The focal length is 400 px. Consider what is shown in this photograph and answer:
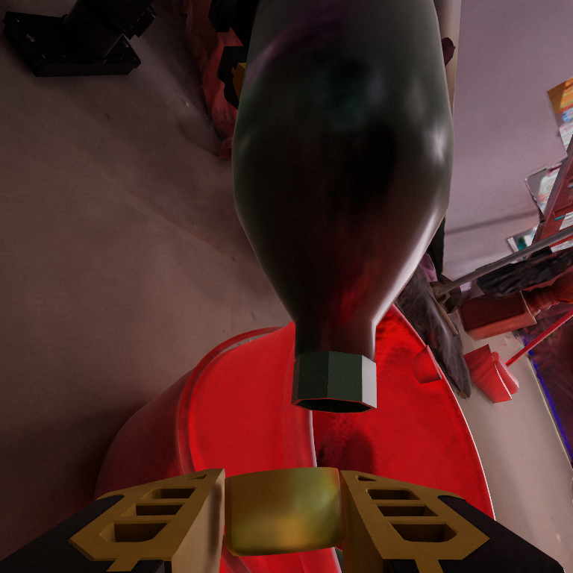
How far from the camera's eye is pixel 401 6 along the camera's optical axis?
14.2cm

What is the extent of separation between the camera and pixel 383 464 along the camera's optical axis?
45.2 cm

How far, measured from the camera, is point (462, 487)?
40.6 cm

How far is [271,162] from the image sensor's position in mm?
125

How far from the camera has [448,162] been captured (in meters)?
0.134

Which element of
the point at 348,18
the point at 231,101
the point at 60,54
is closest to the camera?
the point at 348,18

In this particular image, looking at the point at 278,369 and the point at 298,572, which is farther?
the point at 278,369

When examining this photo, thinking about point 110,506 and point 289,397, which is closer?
point 110,506

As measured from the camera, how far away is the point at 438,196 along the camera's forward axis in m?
0.131

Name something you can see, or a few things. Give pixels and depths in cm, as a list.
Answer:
- mop [440, 328]: 133.4 cm
- green bottle [315, 221]: 11.9 cm

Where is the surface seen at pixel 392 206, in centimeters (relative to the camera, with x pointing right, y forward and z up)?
(3.1, 11.9, 2.4)

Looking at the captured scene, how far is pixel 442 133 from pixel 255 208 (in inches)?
2.58

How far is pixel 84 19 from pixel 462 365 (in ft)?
4.731

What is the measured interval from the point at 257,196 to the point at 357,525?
0.312 feet

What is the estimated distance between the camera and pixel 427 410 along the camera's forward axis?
44.4cm

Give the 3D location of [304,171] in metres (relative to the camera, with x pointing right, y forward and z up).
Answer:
(0.005, 0.119, 0.034)

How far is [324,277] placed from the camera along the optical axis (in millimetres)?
120
